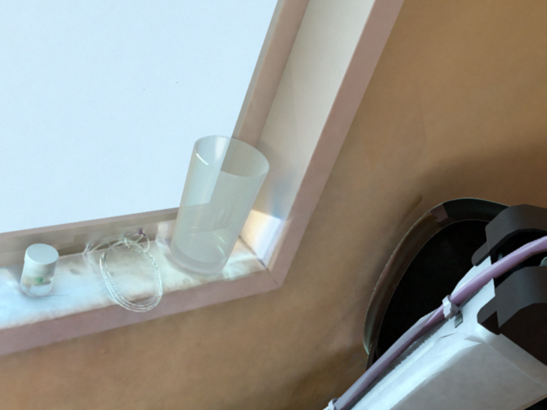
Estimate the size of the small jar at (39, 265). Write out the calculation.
Actual span ≈ 4.2 cm
Endpoints: (34, 295), (44, 243)
Span in the image = √((44 − 34)² + (295 − 243)²) = 53 px
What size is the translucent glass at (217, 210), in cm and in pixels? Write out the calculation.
Actual span ≈ 12.7 cm
Endpoints: (202, 272), (236, 139)
Span in the image = √((236 − 202)² + (272 − 139)²) = 137 px
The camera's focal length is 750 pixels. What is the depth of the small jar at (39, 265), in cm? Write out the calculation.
Depth = focal length × actual span ÷ span in the image = 750 × 4.2 ÷ 53 = 59.4 cm
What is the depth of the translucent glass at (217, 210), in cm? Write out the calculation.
Depth = focal length × actual span ÷ span in the image = 750 × 12.7 ÷ 137 = 69.5 cm
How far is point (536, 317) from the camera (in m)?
0.32
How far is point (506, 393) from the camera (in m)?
0.36
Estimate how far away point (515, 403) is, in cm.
36.1
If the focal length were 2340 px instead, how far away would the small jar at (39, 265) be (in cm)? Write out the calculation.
Depth = focal length × actual span ÷ span in the image = 2340 × 4.2 ÷ 53 = 185.4 cm
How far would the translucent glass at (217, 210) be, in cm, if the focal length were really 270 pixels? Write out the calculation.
Depth = focal length × actual span ÷ span in the image = 270 × 12.7 ÷ 137 = 25.0 cm
